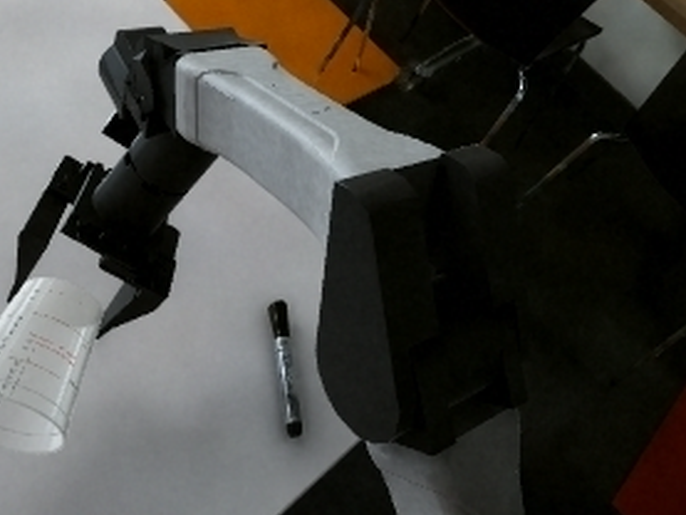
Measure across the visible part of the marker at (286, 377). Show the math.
True size ≈ 9.9 cm
Endpoints: (281, 336), (295, 438)
Apparent size = √((295 - 281)² + (438 - 336)²) = 103 px
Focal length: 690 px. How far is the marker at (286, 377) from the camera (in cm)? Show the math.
Distance from the camera = focal length × true size / apparent size = 690 × 9.9 / 103 = 66.3 cm
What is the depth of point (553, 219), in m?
2.09
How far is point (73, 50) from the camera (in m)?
0.82
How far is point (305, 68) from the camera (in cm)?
207.7
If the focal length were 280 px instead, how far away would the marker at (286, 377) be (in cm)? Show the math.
Distance from the camera = focal length × true size / apparent size = 280 × 9.9 / 103 = 26.9 cm
